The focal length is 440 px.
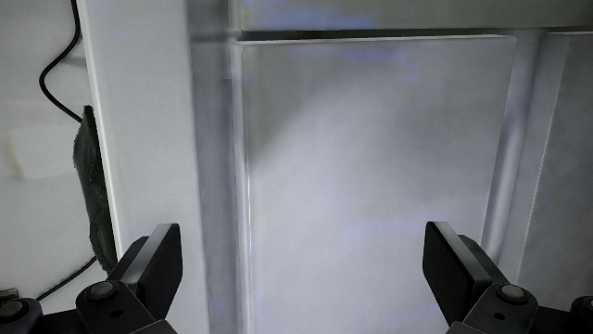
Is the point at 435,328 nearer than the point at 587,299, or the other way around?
the point at 587,299

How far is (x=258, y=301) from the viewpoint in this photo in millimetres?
221

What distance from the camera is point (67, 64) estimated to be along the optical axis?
655mm

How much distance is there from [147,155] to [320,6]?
3.74 inches

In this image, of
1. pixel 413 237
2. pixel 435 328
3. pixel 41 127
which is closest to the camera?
pixel 413 237

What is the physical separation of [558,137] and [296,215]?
7.38 inches

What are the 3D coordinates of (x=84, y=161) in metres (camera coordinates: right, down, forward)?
(-0.206, -0.005, 0.426)

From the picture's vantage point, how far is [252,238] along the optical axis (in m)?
0.207

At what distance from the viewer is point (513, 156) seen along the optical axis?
0.301 meters

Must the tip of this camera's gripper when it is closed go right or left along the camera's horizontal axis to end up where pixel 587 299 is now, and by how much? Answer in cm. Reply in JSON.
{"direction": "right", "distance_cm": 6.5}

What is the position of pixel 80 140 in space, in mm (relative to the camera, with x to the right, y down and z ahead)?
(-221, -27, 446)

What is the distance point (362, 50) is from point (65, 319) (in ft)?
0.511

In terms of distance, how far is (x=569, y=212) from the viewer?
316 mm

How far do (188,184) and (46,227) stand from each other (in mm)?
653

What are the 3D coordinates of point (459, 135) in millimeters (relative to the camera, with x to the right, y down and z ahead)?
(90, -17, 242)

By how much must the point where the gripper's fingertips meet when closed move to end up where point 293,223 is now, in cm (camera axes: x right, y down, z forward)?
(-0.4, 0.4, 5.0)

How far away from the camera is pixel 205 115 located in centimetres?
20.1

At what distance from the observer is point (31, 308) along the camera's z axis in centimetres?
10.1

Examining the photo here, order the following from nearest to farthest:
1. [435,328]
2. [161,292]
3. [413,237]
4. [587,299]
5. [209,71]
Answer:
[587,299]
[161,292]
[209,71]
[413,237]
[435,328]

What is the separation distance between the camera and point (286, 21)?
0.182m

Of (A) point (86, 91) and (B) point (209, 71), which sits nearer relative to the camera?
(B) point (209, 71)

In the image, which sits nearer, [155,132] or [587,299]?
[587,299]

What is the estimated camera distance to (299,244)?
220 millimetres

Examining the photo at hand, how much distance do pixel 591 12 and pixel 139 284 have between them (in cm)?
28.7

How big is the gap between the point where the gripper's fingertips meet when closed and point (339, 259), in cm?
7.8

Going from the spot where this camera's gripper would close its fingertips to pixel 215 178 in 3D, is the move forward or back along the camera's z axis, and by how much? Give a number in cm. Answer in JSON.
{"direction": "forward", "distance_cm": 4.9}

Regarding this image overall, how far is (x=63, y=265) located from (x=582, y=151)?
769 millimetres
